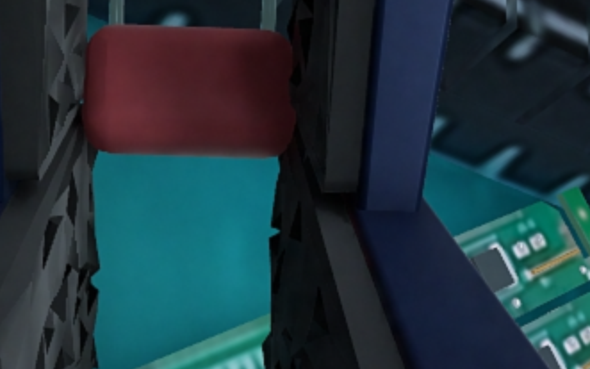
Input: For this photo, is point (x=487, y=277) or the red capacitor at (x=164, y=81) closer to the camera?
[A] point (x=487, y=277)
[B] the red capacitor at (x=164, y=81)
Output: B
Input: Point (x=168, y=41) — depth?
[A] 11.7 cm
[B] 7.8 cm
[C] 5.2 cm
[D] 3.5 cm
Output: B
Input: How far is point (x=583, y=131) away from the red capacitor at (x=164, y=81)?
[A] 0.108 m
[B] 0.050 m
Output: A
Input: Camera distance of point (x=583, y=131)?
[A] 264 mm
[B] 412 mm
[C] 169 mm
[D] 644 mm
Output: C
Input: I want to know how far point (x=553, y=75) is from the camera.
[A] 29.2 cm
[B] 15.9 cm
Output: B
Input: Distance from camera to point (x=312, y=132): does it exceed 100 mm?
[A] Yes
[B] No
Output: B
